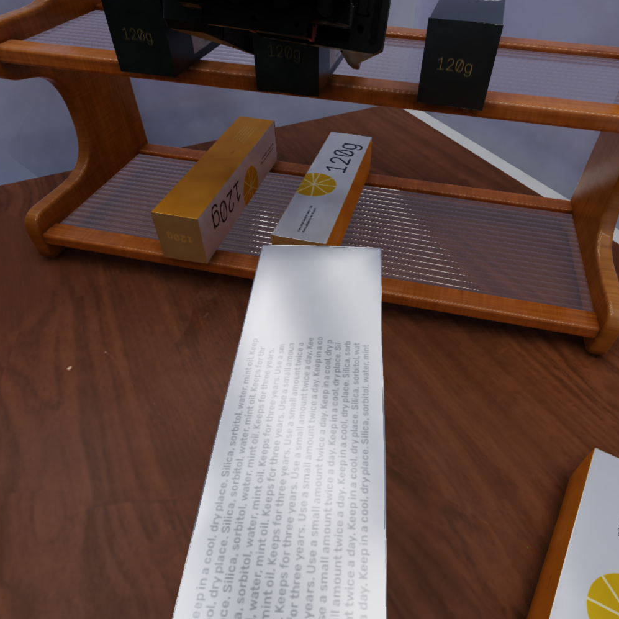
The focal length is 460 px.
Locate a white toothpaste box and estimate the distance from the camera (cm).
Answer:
(341, 169), 42.0 cm

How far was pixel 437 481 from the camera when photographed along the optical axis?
0.917 feet

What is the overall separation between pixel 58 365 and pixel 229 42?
0.828ft

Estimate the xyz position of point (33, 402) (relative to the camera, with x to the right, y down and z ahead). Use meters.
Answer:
(-0.189, 0.065, 0.330)

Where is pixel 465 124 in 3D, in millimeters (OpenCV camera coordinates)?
(219, -257, 638)

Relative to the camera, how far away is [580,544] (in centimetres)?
21.3

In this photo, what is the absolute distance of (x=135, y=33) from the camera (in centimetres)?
29.4

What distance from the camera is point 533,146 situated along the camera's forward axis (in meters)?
0.551

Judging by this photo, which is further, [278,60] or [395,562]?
[278,60]

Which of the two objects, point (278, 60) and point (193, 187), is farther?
point (193, 187)

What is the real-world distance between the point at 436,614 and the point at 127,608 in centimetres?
15.8

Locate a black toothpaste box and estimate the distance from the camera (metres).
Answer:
[452,48], 0.250 metres

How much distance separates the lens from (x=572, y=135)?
0.500 meters

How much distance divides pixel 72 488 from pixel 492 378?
0.944 feet

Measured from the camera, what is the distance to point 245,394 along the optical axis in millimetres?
124

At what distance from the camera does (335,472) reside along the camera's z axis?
4.23 inches

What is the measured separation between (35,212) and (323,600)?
43.0 cm

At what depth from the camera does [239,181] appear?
42.1cm

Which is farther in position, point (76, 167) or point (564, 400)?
point (76, 167)

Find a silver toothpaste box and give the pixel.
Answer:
(279, 518)
